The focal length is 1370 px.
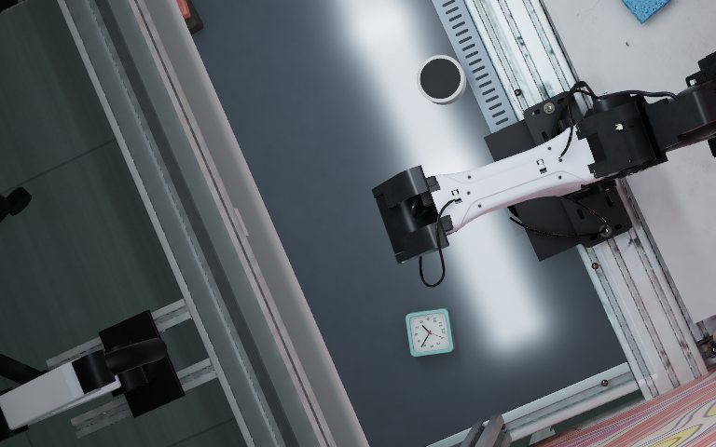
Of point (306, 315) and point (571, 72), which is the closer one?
point (306, 315)

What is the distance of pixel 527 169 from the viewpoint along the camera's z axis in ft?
4.807

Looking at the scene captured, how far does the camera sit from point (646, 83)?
5.886ft

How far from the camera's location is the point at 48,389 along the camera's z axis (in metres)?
1.617

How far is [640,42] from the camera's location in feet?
5.892

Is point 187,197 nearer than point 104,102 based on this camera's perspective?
Yes

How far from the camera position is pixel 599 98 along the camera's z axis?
4.848 ft

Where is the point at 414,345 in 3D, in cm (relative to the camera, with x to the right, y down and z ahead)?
(7.5, 16.3, 181.9)

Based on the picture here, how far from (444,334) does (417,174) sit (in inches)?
15.72

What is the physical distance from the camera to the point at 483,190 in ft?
4.815

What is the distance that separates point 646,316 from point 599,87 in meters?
0.309

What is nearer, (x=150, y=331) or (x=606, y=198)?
(x=606, y=198)

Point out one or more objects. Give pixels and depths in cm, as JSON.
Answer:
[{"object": "white cup", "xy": [445, 73], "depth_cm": 178.9}, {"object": "mint green clock", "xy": [426, 335], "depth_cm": 181.6}]

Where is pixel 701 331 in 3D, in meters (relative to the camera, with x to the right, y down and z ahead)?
(0.454, 0.142, 1.808)

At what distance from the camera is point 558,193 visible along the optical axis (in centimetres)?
164.3

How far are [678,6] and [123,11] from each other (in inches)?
42.80

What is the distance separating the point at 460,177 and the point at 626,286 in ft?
1.411

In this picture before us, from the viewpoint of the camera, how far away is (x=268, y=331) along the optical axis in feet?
2.809
